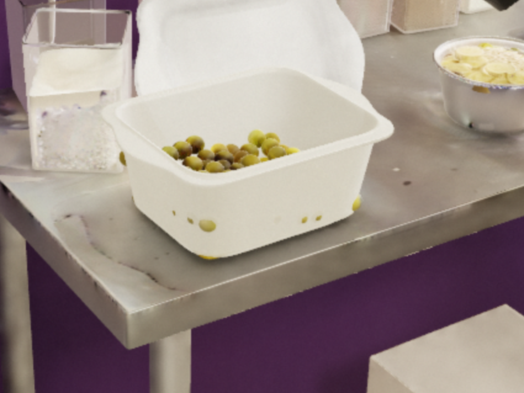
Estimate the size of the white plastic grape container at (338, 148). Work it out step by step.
Actual size ≈ 24.3 cm
Edges: (132, 189), (391, 124)
Apparent size = √((391 − 132)² + (189 − 124)²) = 267 px
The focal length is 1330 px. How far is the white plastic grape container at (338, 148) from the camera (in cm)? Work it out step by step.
Depth = focal length × actual size / apparent size = 1330 × 24.3 / 267 = 121.0 cm
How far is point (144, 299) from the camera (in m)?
1.111
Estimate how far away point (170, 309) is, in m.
1.117
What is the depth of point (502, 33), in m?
1.664
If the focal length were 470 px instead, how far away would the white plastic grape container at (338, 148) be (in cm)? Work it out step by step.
Depth = focal length × actual size / apparent size = 470 × 24.3 / 267 = 42.8 cm
